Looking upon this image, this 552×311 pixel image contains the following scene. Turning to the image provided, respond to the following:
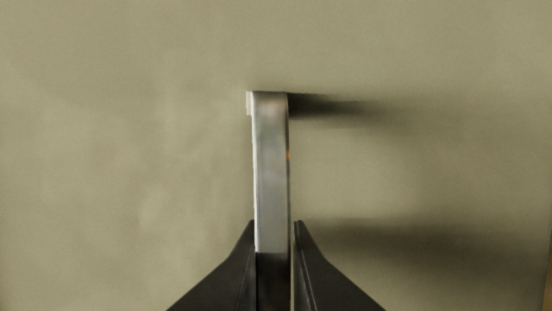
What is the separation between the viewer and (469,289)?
21.0 centimetres

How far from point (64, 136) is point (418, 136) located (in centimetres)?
10.6

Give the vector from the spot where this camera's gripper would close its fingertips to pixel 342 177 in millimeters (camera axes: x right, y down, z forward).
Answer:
(20, -18, 3)

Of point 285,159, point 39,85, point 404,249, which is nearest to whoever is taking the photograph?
point 285,159

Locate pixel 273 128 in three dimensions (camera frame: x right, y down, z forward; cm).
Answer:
(-0.1, -0.7, 16.4)

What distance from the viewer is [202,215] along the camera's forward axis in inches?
7.75

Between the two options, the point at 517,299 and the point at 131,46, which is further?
the point at 517,299

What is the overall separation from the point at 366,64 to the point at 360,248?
0.059 meters

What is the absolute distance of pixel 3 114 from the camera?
0.606ft

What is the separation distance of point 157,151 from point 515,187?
112mm

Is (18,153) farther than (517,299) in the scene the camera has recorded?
No

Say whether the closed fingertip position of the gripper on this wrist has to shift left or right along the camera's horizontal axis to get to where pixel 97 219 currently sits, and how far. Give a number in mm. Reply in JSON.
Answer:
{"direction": "left", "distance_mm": 56}

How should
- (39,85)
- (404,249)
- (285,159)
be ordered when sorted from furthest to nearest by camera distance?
(404,249) → (39,85) → (285,159)

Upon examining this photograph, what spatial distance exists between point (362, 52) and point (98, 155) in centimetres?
8.4

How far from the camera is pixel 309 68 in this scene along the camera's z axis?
0.611ft

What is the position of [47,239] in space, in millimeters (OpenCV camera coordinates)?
(-71, 26, 196)

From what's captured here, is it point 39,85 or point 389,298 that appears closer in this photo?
point 39,85

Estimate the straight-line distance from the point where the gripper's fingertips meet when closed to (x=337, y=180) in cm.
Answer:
2.5

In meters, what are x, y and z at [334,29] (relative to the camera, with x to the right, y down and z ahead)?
(0.017, -0.036, 0.184)

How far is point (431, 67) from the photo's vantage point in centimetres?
18.8

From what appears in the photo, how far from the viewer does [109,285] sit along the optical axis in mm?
201

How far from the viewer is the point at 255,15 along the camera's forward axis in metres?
0.181

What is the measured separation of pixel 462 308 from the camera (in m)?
0.211

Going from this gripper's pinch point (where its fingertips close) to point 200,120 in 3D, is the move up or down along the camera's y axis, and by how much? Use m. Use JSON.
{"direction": "up", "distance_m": 0.036}

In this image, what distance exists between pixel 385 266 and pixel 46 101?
0.382 ft

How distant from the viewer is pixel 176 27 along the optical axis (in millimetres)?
181
